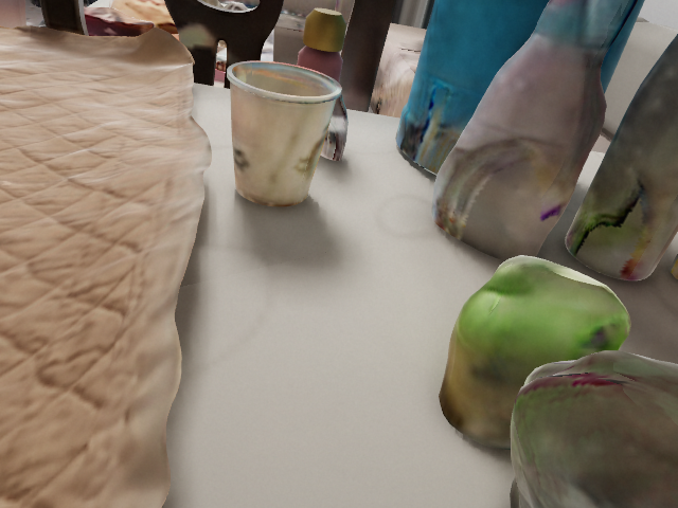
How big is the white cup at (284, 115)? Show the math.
Real span ≈ 10.1 cm
Opposite edges: (284, 63), (284, 206)
Apparent span = 206 − 63 = 143 px
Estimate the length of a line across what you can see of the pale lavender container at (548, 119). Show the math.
Real span ≈ 7.5 cm
Opposite edges: (489, 85), (593, 146)
Apparent span = √((593 − 489)² + (146 − 85)²) = 121 px
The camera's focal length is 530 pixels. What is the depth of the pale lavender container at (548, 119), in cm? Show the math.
Depth = focal length × real span / apparent span = 530 × 7.5 / 121 = 32.9 cm
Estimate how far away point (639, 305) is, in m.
0.341
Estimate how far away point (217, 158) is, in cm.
41.0
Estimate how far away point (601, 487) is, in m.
0.137
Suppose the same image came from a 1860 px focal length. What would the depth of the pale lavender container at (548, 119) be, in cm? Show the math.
Depth = focal length × real span / apparent span = 1860 × 7.5 / 121 = 115.3 cm
